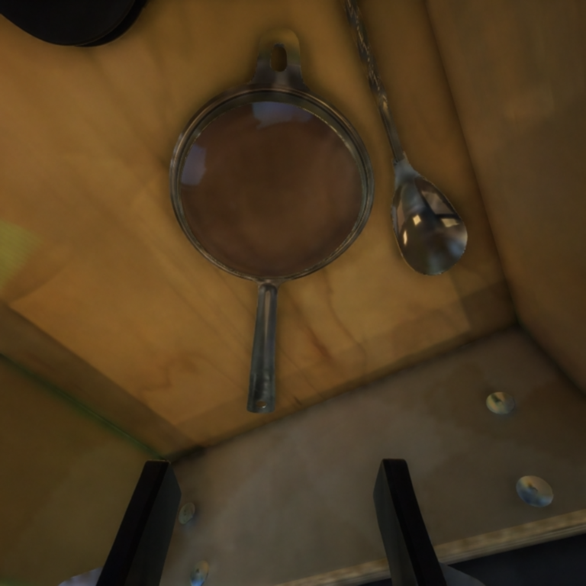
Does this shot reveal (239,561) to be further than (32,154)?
Yes

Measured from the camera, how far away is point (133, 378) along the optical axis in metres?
0.190

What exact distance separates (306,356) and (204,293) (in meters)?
0.065

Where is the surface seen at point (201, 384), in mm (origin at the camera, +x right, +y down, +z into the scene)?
(-53, 53, 194)

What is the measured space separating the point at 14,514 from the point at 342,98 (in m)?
0.226

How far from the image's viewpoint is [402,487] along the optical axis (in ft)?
0.285

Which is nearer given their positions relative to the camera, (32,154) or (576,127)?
(576,127)

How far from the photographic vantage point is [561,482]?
11.9cm

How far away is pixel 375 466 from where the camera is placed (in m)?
0.159

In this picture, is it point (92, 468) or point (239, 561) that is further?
point (92, 468)

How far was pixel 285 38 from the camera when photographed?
3.99 inches

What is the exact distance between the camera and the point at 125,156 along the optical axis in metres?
0.124

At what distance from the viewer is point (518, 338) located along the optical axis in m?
0.168

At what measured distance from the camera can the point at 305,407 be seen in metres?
0.208

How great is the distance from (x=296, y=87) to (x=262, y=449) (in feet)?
0.621

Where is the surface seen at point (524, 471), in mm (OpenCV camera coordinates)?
(88, 68, 127)

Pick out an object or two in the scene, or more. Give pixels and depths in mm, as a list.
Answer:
- bar spoon (413, 223): 138 mm
- small mesh strainer (281, 194): 112 mm

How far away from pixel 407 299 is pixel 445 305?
20 millimetres
